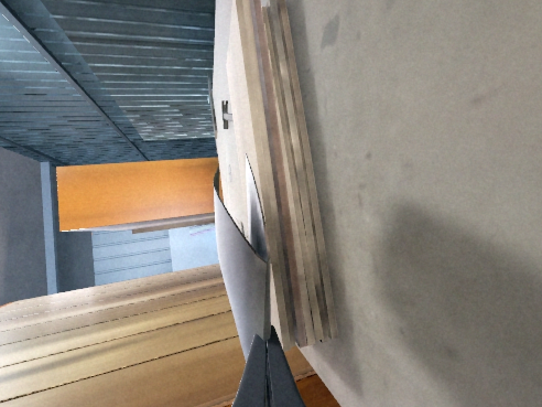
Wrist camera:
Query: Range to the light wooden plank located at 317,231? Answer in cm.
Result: 28.1
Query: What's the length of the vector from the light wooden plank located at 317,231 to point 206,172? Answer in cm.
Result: 161.5
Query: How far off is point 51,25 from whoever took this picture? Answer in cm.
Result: 105.9
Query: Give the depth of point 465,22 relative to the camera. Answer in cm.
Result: 11.9
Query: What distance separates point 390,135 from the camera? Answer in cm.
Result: 17.0
